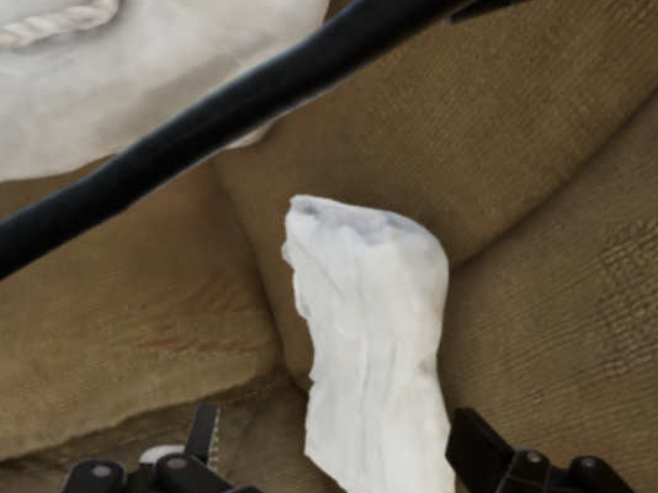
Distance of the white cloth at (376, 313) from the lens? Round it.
23 cm
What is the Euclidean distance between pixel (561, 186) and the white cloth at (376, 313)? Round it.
12 cm
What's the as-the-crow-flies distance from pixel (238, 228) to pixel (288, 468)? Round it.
23 cm
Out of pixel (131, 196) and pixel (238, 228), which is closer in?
Pixel (131, 196)
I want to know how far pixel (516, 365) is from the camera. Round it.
23 cm
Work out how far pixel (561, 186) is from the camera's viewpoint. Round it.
22 cm
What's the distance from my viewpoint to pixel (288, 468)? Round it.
32 cm
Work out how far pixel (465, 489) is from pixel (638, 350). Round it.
14 cm
